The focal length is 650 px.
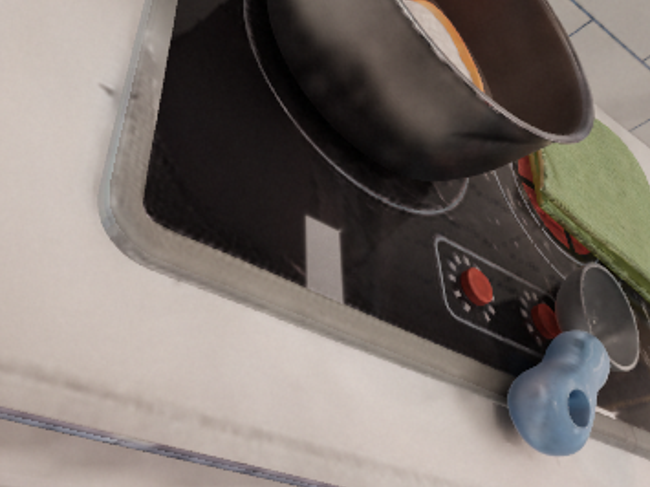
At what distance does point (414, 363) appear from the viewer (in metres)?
0.179

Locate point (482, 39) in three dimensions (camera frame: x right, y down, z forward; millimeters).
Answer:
(61, -81, 257)

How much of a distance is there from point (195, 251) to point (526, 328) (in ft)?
0.427

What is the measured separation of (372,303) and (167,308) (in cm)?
6.1

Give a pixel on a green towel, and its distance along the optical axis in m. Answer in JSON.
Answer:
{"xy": [590, 174], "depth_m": 0.315}

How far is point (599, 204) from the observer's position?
30.3cm

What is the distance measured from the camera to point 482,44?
0.257 meters

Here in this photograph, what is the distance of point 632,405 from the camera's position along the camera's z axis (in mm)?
253

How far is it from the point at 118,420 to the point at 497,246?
6.29 inches

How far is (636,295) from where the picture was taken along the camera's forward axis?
30.8 centimetres

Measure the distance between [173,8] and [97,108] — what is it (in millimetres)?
45

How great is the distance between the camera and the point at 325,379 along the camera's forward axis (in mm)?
157

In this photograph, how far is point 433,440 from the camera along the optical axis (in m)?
0.175

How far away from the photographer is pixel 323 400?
15.4cm

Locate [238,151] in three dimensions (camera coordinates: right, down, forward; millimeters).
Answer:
(-23, -24, 166)
